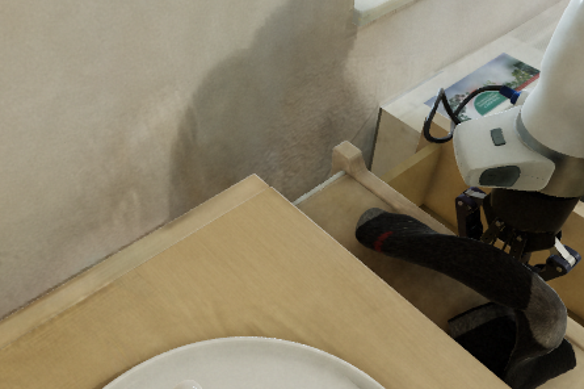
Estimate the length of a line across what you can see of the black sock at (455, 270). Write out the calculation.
Physical span ≈ 19.5 cm
Endpoints: (391, 213), (567, 371)
Apparent span = √((567 − 391)² + (371 − 213)²) = 237 px
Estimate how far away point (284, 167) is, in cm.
72.0
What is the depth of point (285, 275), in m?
0.45
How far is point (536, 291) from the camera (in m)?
0.38
